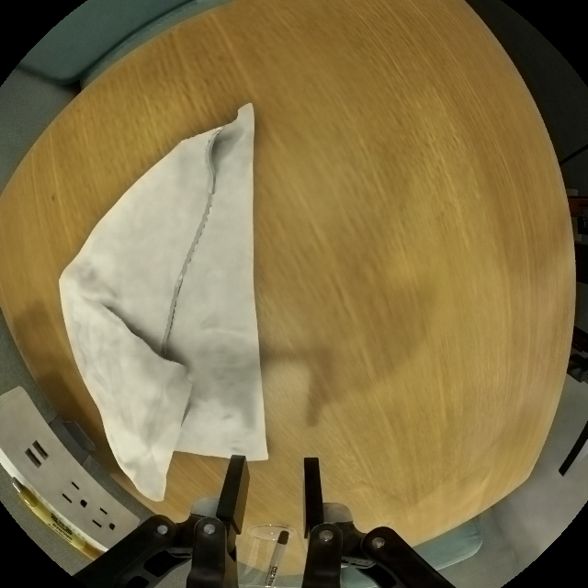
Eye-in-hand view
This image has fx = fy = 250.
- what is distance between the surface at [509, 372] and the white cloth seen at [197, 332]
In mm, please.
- 212 mm
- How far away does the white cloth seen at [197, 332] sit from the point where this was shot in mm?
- 111 mm
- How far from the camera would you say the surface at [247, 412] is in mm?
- 125 mm
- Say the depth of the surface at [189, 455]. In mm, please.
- 137 mm
